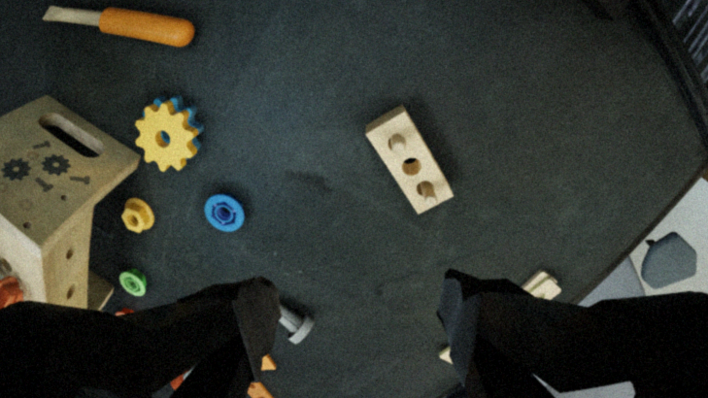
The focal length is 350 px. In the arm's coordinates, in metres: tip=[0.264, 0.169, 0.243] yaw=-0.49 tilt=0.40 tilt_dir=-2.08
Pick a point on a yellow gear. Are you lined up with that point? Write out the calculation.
Yellow gear: at (177, 157)
Going straight down, the gripper lands at: (365, 129)
Gap right in the image ≈ -0.138 m
Gap up in the image ≈ -0.007 m
Image right, in the arm's axes = (cos(yaw), sin(yaw)) = (cos(-0.49), sin(-0.49)) = (0.882, -0.471)
Image up, in the arm's axes = (-sin(yaw), cos(yaw)) = (0.471, 0.882)
Move = gap right × image right + gap up × image up = -0.138 × (0.882, -0.471) + (-0.007) × (0.471, 0.882) = (-0.125, 0.059) m
Target = tip + move = (0.264, 0.169) + (-0.125, 0.059) = (0.139, 0.228) m
Length of the move = √((-0.125)² + 0.059²) = 0.138 m
Lined up (within 0.02 m)? 0.138 ≥ 0.02, so no
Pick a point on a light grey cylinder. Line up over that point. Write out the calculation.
Light grey cylinder: at (288, 318)
Going straight down, the gripper lands at: (365, 129)
Gap right in the image ≈ -0.074 m
Gap up in the image ≈ -0.173 m
Image right, in the arm's axes = (cos(yaw), sin(yaw)) = (cos(-0.49), sin(-0.49)) = (0.882, -0.471)
Image up, in the arm's axes = (-sin(yaw), cos(yaw)) = (0.471, 0.882)
Move = gap right × image right + gap up × image up = -0.074 × (0.882, -0.471) + (-0.173) × (0.471, 0.882) = (-0.147, -0.118) m
Target = tip + move = (0.264, 0.169) + (-0.147, -0.118) = (0.117, 0.051) m
Length of the move = √((-0.147)² + (-0.118)²) = 0.189 m
Lined up before the move (within 0.02 m)? 0.189 ≥ 0.02, so no
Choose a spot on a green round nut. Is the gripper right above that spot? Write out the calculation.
Green round nut: at (134, 284)
Going straight down, the gripper lands at: (365, 129)
Gap right in the image ≈ -0.253 m
Gap up in the image ≈ -0.151 m
Image right, in the arm's axes = (cos(yaw), sin(yaw)) = (cos(-0.49), sin(-0.49)) = (0.882, -0.471)
Image up, in the arm's axes = (-sin(yaw), cos(yaw)) = (0.471, 0.882)
Move = gap right × image right + gap up × image up = -0.253 × (0.882, -0.471) + (-0.151) × (0.471, 0.882) = (-0.294, -0.014) m
Target = tip + move = (0.264, 0.169) + (-0.294, -0.014) = (-0.030, 0.155) m
Length of the move = √((-0.294)² + (-0.014)²) = 0.294 m
Lined up (within 0.02 m)? 0.294 ≥ 0.02, so no
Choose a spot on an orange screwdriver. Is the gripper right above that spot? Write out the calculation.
Orange screwdriver: at (142, 22)
Going straight down, the gripper lands at: (365, 129)
Gap right in the image ≈ -0.147 m
Gap up in the image ≈ 0.095 m
Image right, in the arm's axes = (cos(yaw), sin(yaw)) = (cos(-0.49), sin(-0.49)) = (0.882, -0.471)
Image up, in the arm's axes = (-sin(yaw), cos(yaw)) = (0.471, 0.882)
Move = gap right × image right + gap up × image up = -0.147 × (0.882, -0.471) + 0.095 × (0.471, 0.882) = (-0.085, 0.153) m
Target = tip + move = (0.264, 0.169) + (-0.085, 0.153) = (0.179, 0.322) m
Length of the move = √((-0.085)² + 0.153²) = 0.175 m
Lined up (within 0.02 m)? 0.175 ≥ 0.02, so no
